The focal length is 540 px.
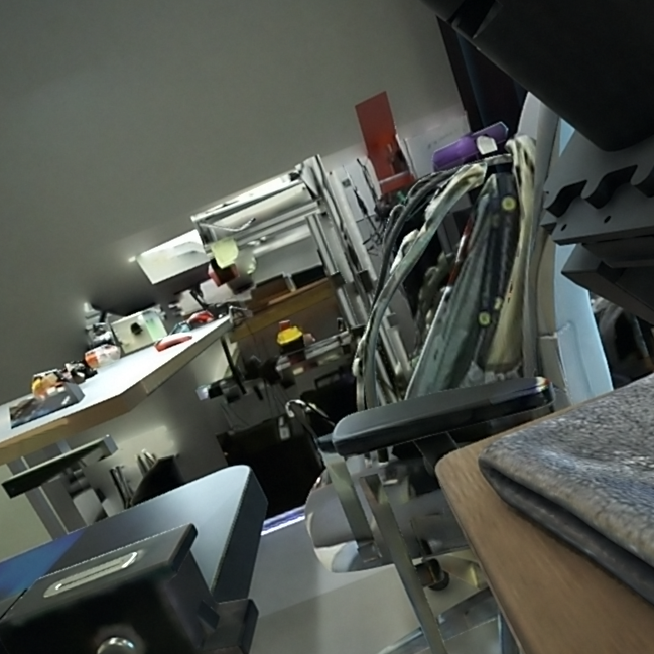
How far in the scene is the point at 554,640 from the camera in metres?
0.145

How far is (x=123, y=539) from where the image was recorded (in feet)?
0.801

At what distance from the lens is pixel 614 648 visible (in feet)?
0.441

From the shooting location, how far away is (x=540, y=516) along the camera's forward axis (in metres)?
0.191

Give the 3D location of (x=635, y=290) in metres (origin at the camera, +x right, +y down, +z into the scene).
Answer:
(0.100, -0.011, 0.172)

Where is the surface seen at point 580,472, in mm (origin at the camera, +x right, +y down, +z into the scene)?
(88, 51, 177)

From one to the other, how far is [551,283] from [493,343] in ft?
0.598

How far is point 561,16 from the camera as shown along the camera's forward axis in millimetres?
125

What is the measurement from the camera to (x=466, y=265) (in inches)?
29.73

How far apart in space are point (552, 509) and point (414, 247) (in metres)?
0.568

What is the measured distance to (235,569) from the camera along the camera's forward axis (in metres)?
0.191

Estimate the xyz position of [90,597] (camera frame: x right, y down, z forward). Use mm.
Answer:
(-42, 49, 95)

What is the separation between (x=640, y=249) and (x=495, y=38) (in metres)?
0.065

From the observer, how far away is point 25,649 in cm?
9.7

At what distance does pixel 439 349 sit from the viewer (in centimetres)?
76.0
